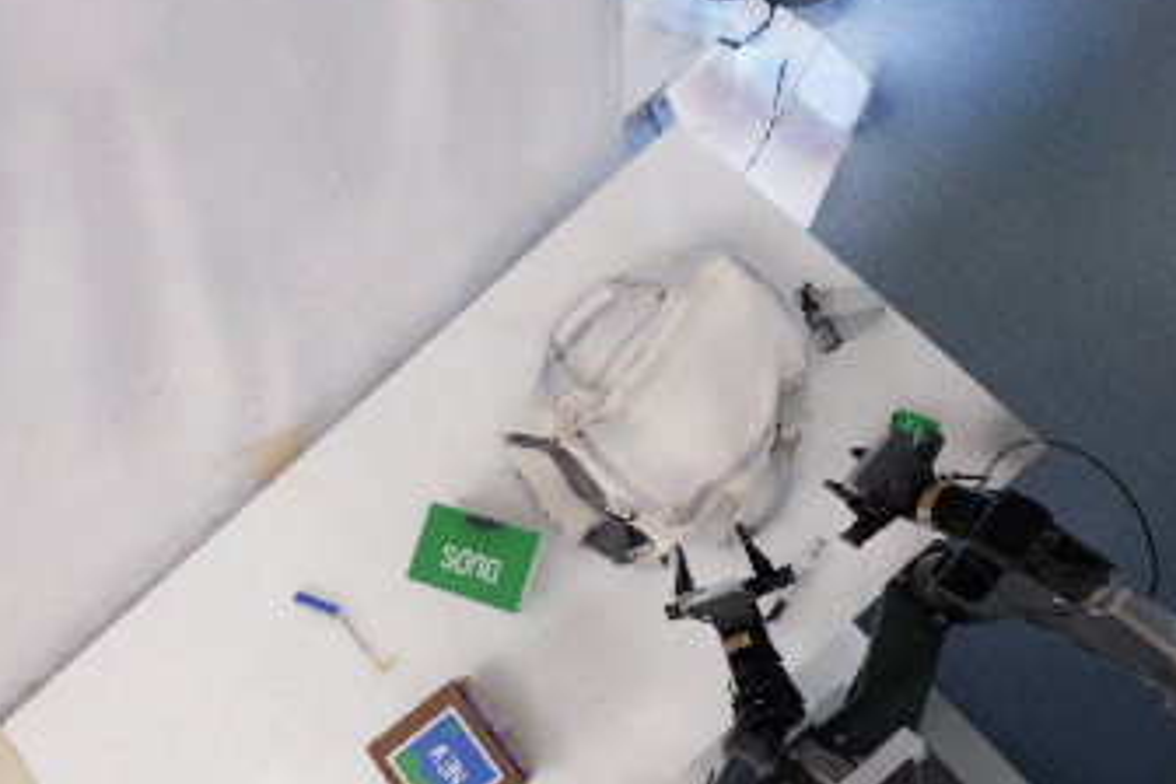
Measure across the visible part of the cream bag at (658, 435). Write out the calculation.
True span ≈ 46.4 cm
Endpoints: (598, 552), (750, 259)
Apparent span = √((750 - 598)² + (552 - 259)²) = 330 px
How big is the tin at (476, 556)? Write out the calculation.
True span ≈ 17.7 cm
Endpoints: (420, 538), (535, 576)
Apparent span = √((535 - 420)² + (576 - 538)²) = 121 px
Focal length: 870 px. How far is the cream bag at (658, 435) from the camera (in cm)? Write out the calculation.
Depth = focal length · true span / apparent span = 870 · 46.4 / 330 = 122.3 cm
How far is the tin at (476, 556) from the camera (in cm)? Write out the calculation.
Depth = focal length · true span / apparent span = 870 · 17.7 / 121 = 127.3 cm
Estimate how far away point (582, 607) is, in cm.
129.8
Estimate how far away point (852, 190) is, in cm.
209.7
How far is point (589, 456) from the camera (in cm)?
122.4
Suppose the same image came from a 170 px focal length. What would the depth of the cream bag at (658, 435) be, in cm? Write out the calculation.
Depth = focal length · true span / apparent span = 170 · 46.4 / 330 = 23.9 cm
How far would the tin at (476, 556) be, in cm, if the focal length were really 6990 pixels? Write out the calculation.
Depth = focal length · true span / apparent span = 6990 · 17.7 / 121 = 1022.5 cm
